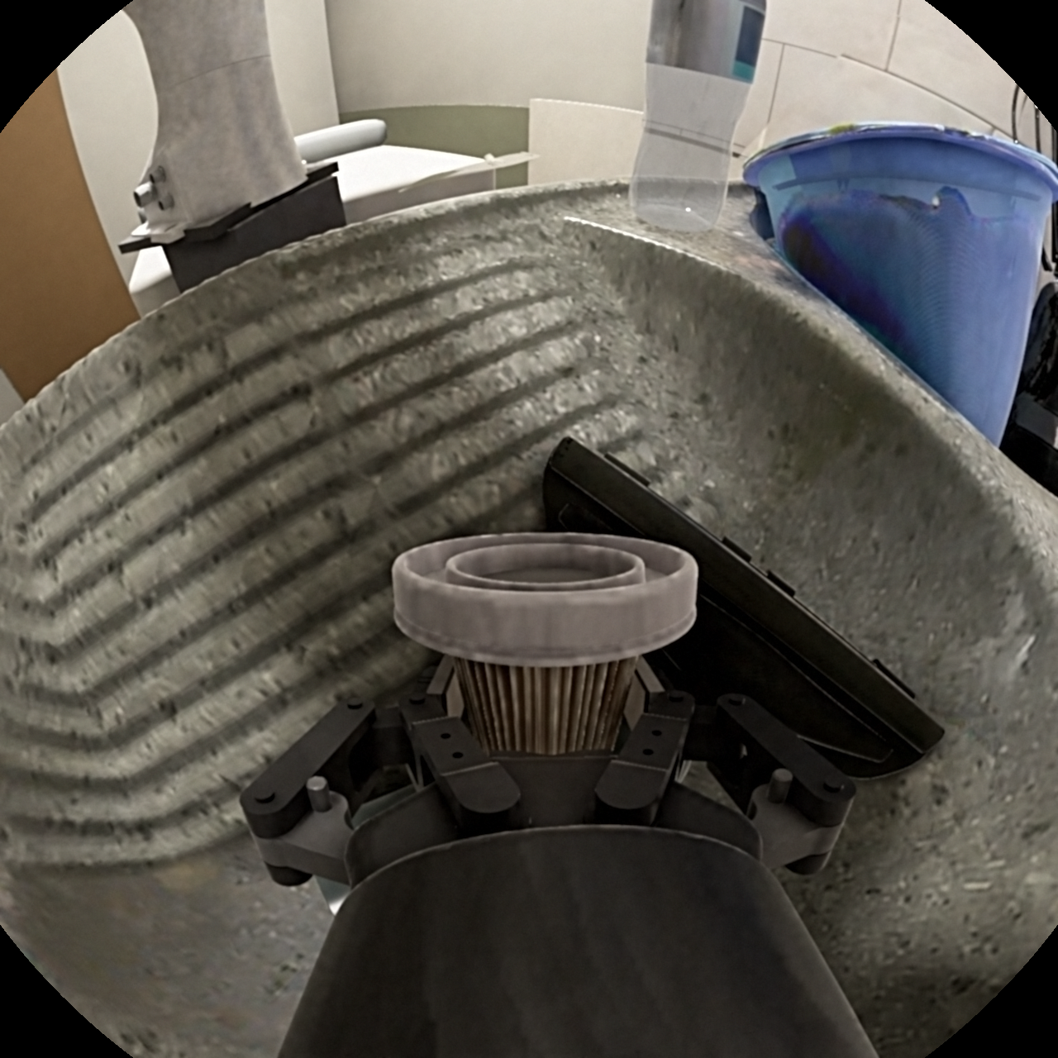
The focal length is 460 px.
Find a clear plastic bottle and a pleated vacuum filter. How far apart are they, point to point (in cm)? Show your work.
Clear plastic bottle: at (715, 88), depth ≈ 14.6 cm
Pleated vacuum filter: at (535, 602), depth ≈ 10.3 cm
Difference in the image plane ≈ 27.1 cm
Depth difference = 14.6 - 10.3 = 4.3 cm
Total distance = √(difference in the image plane² + depth difference²) = √(27.1² + 4.3²) = 27.4 cm
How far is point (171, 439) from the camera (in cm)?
16.5
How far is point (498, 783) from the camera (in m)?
0.079
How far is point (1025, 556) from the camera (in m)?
0.122
